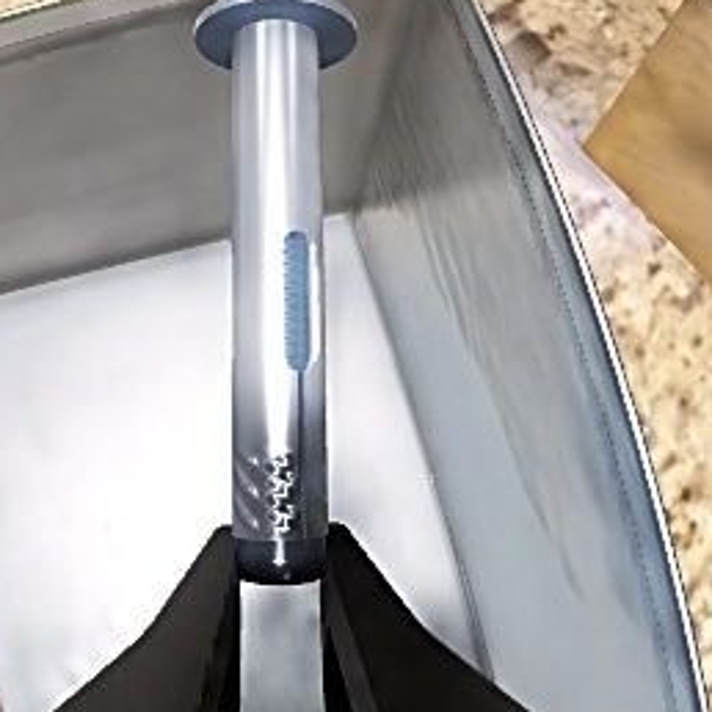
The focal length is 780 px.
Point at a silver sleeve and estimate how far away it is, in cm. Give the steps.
Location: (274, 183)
Endpoints: (271, 19), (280, 540)
Span in the image = √((280 - 271)² + (540 - 19)²) = 521 px
Actual span ≈ 6.9 cm
Distance from the camera = focal length × actual span / span in the image = 780 × 6.9 / 521 = 10.3 cm
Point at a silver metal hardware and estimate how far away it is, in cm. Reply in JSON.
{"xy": [296, 4], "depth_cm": 10.0}
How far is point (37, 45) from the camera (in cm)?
16.1
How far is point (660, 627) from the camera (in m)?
0.122
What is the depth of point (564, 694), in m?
0.172
